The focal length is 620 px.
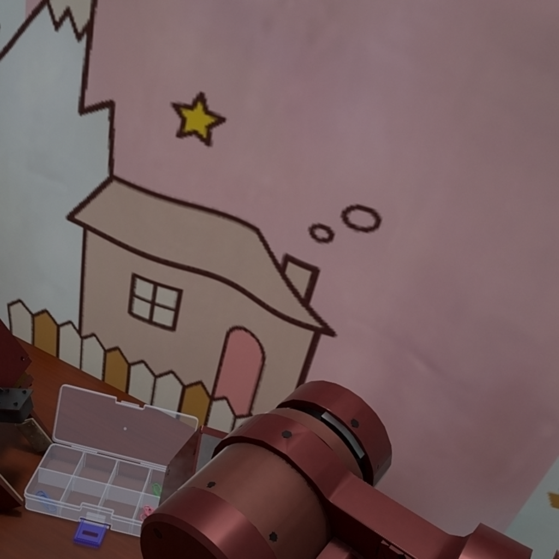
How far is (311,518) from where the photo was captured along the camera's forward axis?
23.4 centimetres

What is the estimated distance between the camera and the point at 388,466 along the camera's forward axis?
282 millimetres

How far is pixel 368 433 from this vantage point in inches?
10.61

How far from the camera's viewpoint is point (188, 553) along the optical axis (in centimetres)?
21.9

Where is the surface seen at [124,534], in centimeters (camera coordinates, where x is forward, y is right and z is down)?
(57.7, -14.3, 23.5)

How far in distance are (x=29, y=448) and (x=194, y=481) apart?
0.460 meters

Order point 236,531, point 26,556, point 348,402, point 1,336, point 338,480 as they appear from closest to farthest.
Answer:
point 236,531
point 338,480
point 348,402
point 26,556
point 1,336

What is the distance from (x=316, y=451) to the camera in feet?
0.808

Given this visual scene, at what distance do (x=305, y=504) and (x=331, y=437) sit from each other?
0.106 ft

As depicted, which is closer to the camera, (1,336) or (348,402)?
(348,402)

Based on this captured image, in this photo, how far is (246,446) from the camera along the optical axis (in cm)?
25.0

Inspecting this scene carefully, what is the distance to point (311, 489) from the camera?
238mm

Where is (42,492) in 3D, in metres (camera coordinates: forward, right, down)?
(0.588, -0.223, 0.201)

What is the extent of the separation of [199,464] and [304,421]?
174mm

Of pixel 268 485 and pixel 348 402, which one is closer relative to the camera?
pixel 268 485

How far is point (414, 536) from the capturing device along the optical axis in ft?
0.743

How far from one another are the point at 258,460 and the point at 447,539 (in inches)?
2.94

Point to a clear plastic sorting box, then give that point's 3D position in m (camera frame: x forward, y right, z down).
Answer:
(122, 427), at (0.610, -0.154, 0.144)
